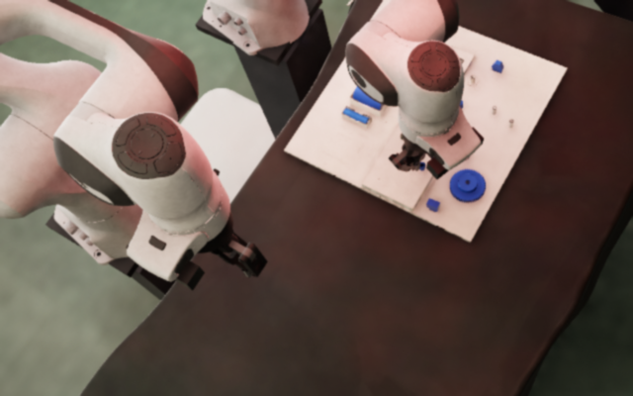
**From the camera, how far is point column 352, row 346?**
approximately 125 centimeters

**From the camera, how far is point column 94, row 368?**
approximately 209 centimeters

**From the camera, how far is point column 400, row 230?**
approximately 132 centimeters

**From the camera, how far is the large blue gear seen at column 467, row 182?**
approximately 132 centimeters

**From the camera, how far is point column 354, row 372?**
approximately 123 centimeters

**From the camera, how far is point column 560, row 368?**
approximately 190 centimeters

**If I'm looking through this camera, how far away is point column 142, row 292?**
approximately 215 centimeters

